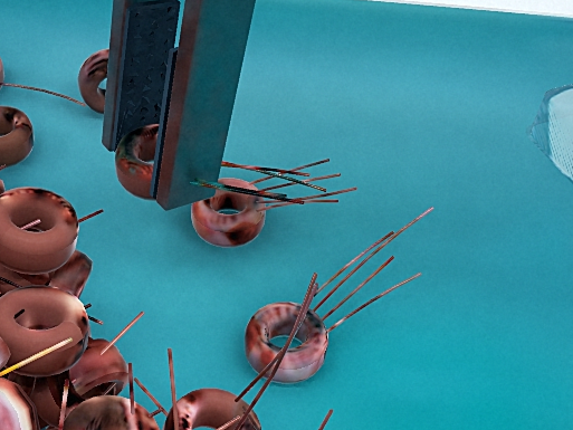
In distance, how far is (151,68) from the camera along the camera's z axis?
1.083ft

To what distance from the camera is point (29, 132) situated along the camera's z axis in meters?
0.401

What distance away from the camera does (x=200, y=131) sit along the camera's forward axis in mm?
312

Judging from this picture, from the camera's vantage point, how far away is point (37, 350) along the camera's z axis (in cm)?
26.3

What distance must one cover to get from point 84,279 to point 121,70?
0.068 m

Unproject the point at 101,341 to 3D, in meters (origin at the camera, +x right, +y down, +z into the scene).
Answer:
(-0.053, 0.036, 0.294)

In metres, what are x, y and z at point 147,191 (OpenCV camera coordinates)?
(-0.044, -0.007, 0.331)

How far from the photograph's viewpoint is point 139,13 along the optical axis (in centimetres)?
31.4

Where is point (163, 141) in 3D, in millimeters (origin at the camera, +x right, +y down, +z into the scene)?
(-37, -22, 317)

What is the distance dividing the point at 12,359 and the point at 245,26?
112 millimetres

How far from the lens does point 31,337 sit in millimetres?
263

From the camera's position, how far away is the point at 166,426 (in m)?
0.274

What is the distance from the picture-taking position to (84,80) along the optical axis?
413mm

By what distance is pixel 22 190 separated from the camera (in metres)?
0.298
